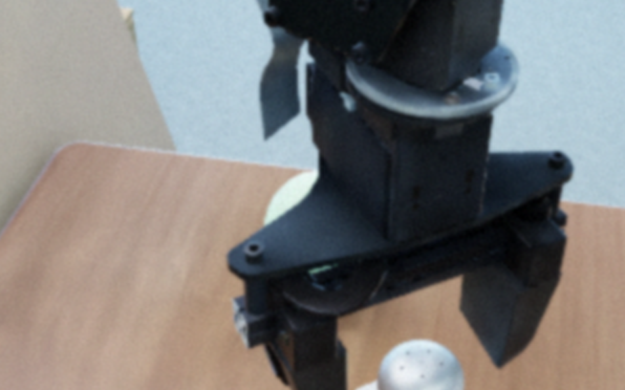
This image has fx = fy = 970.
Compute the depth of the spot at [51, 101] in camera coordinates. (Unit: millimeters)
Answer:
496
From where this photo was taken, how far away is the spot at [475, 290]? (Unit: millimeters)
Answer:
294
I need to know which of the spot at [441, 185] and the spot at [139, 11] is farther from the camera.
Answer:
spot at [139, 11]
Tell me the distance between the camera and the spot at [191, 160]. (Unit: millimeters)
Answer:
476
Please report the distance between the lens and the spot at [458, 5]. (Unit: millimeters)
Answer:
199
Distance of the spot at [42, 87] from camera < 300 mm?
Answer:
no
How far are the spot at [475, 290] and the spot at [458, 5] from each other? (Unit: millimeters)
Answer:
119
